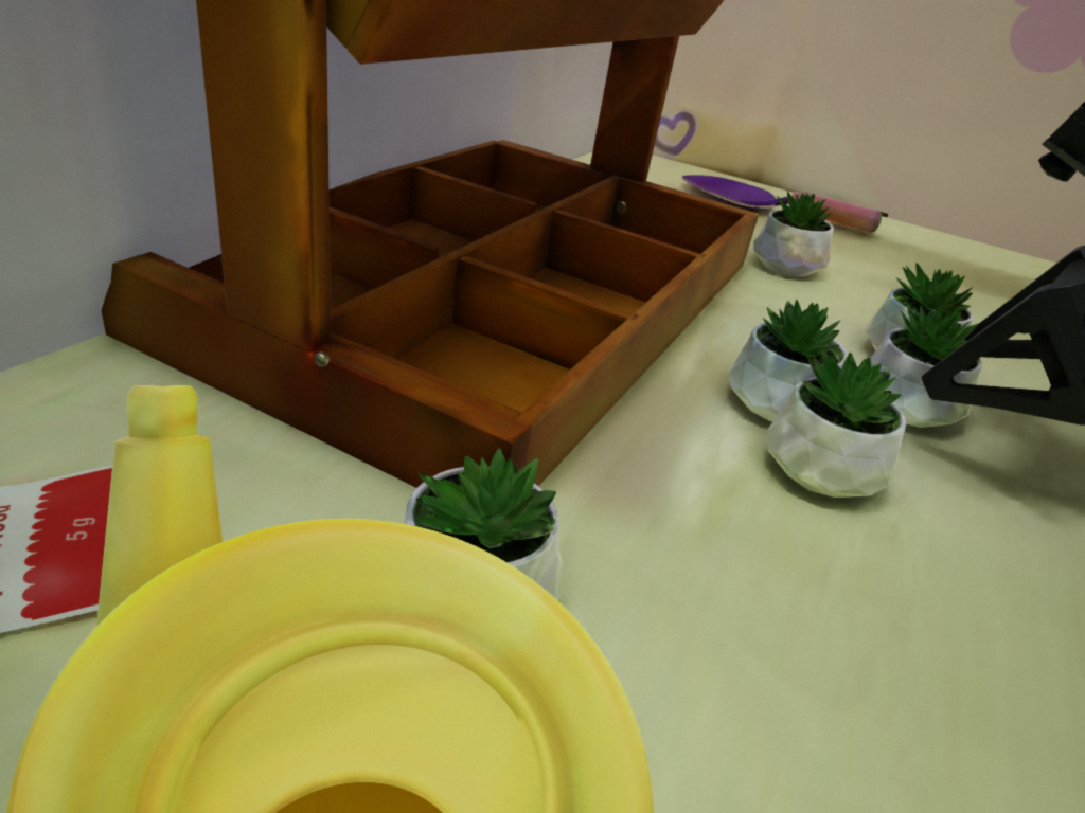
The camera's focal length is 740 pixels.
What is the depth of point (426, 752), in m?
0.121
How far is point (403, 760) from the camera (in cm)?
12.0
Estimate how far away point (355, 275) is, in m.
0.497
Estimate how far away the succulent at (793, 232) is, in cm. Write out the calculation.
True size ≈ 6.7 cm
Endpoints: (788, 274), (798, 197)
Size in the image = √((798 - 788)² + (274 - 197)²) = 78 px
Distance from the camera = focal length · true size / size in the image = 740 · 6.7 / 78 = 63.6 cm
